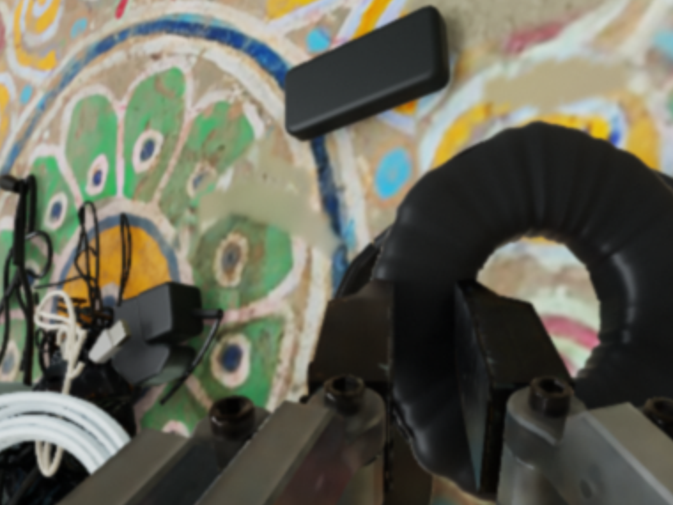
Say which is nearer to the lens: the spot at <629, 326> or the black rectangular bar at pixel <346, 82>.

the spot at <629, 326>

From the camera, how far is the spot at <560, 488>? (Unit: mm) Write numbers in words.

fifty-six millimetres

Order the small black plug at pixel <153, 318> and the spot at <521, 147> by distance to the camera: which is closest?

the spot at <521, 147>

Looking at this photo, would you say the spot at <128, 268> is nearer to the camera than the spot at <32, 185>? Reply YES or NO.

YES

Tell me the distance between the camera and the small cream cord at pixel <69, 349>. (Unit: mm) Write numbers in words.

three hundred fifty-two millimetres

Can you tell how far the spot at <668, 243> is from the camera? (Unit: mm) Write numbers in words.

one hundred ten millimetres

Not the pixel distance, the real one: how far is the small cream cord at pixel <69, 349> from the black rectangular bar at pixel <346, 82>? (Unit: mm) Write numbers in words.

two hundred thirty-three millimetres

